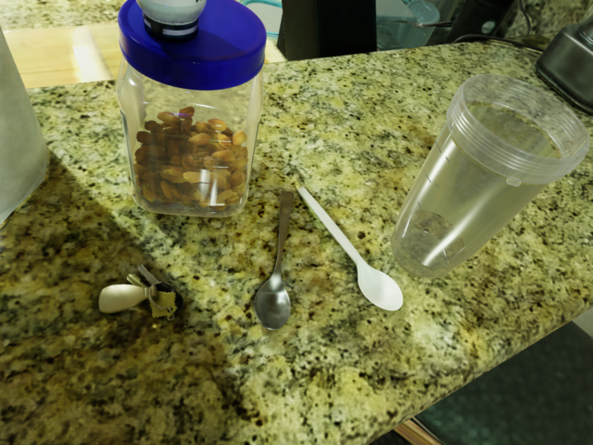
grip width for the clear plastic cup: 3.6 in
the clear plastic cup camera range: 11.6 in
